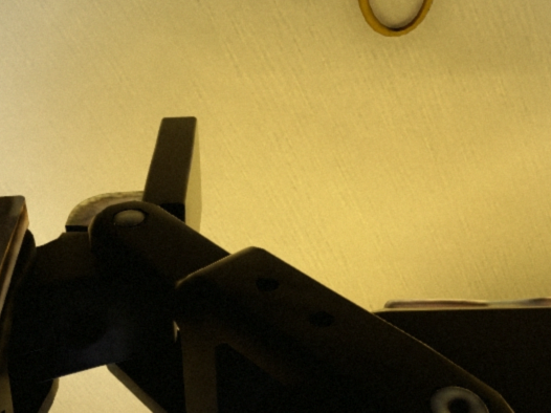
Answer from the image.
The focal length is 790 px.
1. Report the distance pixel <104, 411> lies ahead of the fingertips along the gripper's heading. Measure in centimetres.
Roughly 8.3 cm
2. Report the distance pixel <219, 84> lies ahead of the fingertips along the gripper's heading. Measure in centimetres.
Roughly 8.1 cm
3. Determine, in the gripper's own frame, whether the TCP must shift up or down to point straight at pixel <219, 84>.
Down
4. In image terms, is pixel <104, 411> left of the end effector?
Yes
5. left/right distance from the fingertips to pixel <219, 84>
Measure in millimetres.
44 mm to the left
